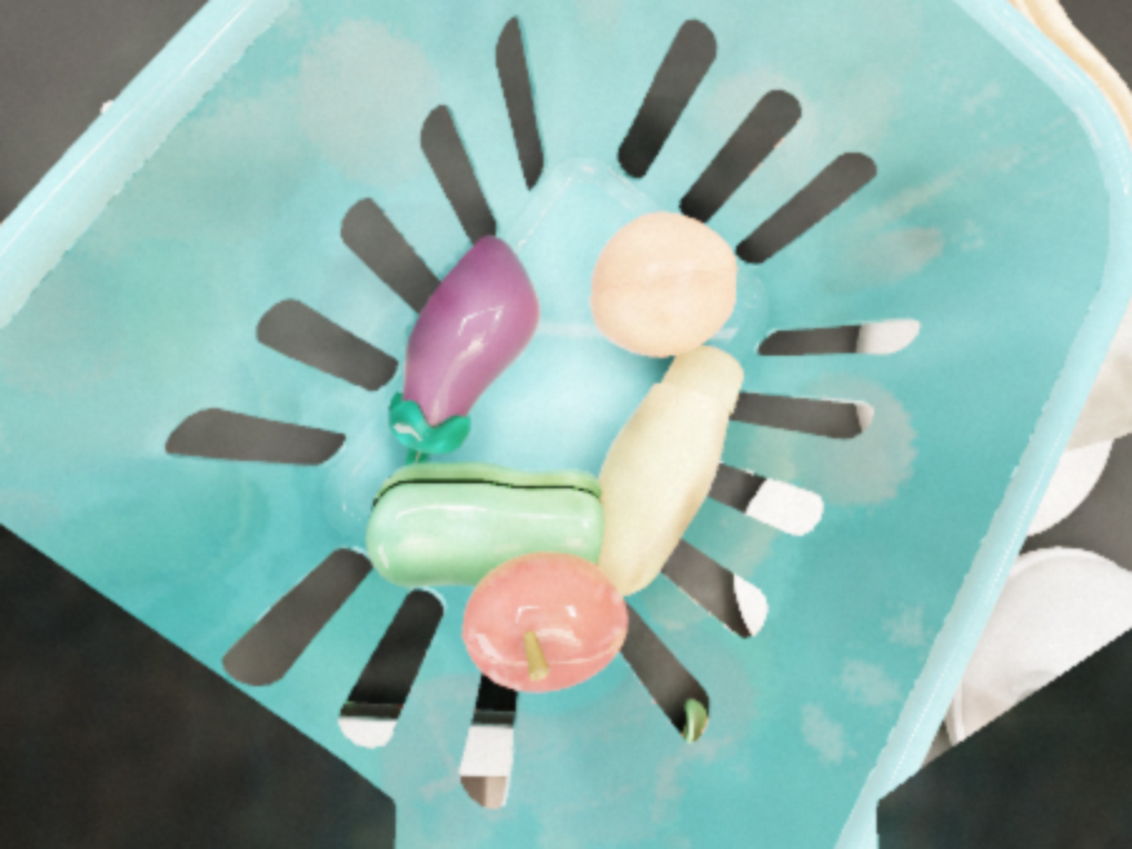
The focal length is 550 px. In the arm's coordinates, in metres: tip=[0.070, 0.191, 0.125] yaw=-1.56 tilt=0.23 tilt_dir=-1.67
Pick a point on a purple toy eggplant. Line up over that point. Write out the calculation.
Purple toy eggplant: at (454, 334)
Spot straight below the gripper: (555, 592)
Error right in the picture ≈ -0.032 m
Error up in the picture ≈ 0.078 m
Picture right, in the arm's axes = (cos(yaw), sin(yaw)) = (cos(-1.56), sin(-1.56)) = (0.011, -1.000)
Picture up, in the arm's axes = (-sin(yaw), cos(yaw)) = (1.000, 0.011)
Move = error right * picture right + error up * picture up = -0.032 * (0.011, -1.000) + 0.078 * (1.000, 0.011) = (0.078, 0.033) m
Goal = tip + move = (0.070, 0.191) + (0.078, 0.033) = (0.148, 0.224) m
Length of the move = sqrt(0.078^2 + 0.033^2) = 0.085 m
Lined up before the move (within 0.02 m)? 0.085 >= 0.02, so no
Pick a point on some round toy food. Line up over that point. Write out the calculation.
Round toy food: at (652, 274)
Spot straight below the gripper: (555, 592)
Error right in the picture ≈ 0.031 m
Error up in the picture ≈ 0.099 m
Picture right, in the arm's axes = (cos(yaw), sin(yaw)) = (cos(-1.56), sin(-1.56)) = (0.011, -1.000)
Picture up, in the arm's axes = (-sin(yaw), cos(yaw)) = (1.000, 0.011)
Move = error right * picture right + error up * picture up = 0.031 * (0.011, -1.000) + 0.099 * (1.000, 0.011) = (0.099, -0.030) m
Goal = tip + move = (0.070, 0.191) + (0.099, -0.030) = (0.169, 0.161) m
Length of the move = sqrt(0.099^2 + (-0.030)^2) = 0.103 m
Lined up before the move (within 0.02 m)? 0.103 >= 0.02, so no
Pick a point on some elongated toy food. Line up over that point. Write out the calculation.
Elongated toy food: at (667, 437)
Spot straight below the gripper: (555, 592)
Error right in the picture ≈ 0.038 m
Error up in the picture ≈ 0.046 m
Picture right, in the arm's axes = (cos(yaw), sin(yaw)) = (cos(-1.56), sin(-1.56)) = (0.011, -1.000)
Picture up, in the arm's axes = (-sin(yaw), cos(yaw)) = (1.000, 0.011)
Move = error right * picture right + error up * picture up = 0.038 * (0.011, -1.000) + 0.046 * (1.000, 0.011) = (0.046, -0.037) m
Goal = tip + move = (0.070, 0.191) + (0.046, -0.037) = (0.116, 0.154) m
Length of the move = sqrt(0.046^2 + (-0.037)^2) = 0.059 m
Lined up before the move (within 0.02 m)? 0.059 >= 0.02, so no
